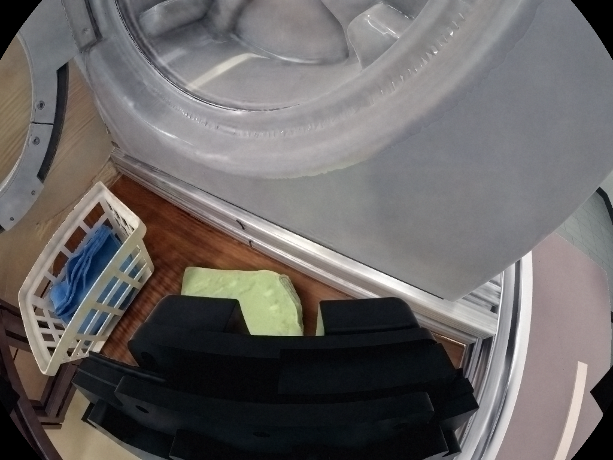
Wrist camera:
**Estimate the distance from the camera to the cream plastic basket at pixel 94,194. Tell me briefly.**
About 16.7 cm.

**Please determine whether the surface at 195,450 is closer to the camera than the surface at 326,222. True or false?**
true

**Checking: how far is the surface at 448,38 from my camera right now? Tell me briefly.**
5.3 cm or so.

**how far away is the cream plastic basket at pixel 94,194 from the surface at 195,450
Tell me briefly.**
24.4 cm

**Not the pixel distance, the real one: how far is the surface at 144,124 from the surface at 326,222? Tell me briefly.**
Best guess: 16.0 cm.

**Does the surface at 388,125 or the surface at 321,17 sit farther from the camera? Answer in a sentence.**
The surface at 321,17 is the farther one.

